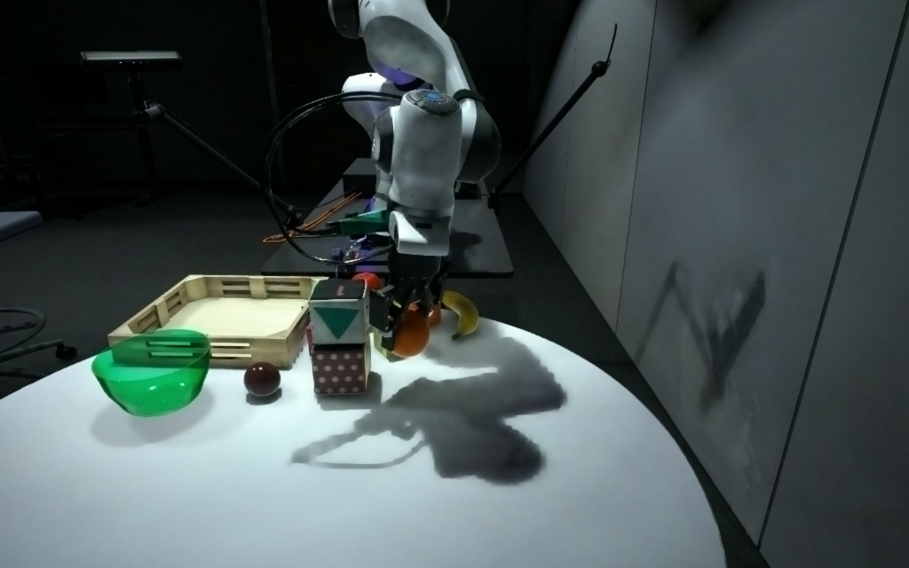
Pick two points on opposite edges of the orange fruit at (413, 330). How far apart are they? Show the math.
Actual span ≈ 6.6 cm
Edge pixels: (407, 356), (418, 312)
Span in the image = √((418 - 407)² + (356 - 312)²) = 45 px
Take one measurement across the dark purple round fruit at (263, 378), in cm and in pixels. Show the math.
Actual span ≈ 5.1 cm
Edge pixels: (244, 378), (280, 378)
Span in the image = 280 - 244 = 36 px
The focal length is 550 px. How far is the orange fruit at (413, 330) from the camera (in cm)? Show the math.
Distance = focal length × actual span / span in the image = 550 × 6.6 / 45 = 80.7 cm
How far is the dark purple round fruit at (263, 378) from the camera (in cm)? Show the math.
Distance = focal length × actual span / span in the image = 550 × 5.1 / 36 = 77.9 cm
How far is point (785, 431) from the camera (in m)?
1.332
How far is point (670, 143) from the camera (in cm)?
196.3
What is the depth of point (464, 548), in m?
0.571
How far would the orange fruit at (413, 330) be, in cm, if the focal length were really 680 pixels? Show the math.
Distance = focal length × actual span / span in the image = 680 × 6.6 / 45 = 99.7 cm
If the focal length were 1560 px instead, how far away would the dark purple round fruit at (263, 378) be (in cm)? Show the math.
Distance = focal length × actual span / span in the image = 1560 × 5.1 / 36 = 221.0 cm
